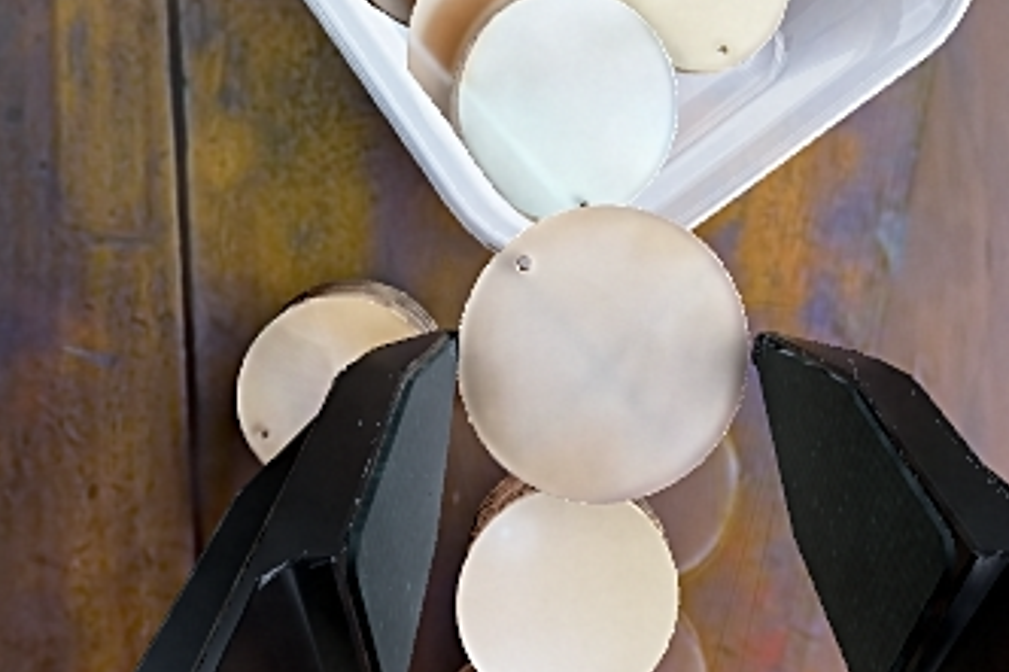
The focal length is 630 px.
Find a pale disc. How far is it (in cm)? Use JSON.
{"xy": [578, 68], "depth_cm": 13.6}
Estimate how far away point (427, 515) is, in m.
0.078
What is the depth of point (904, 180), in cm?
17.7
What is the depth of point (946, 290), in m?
0.178
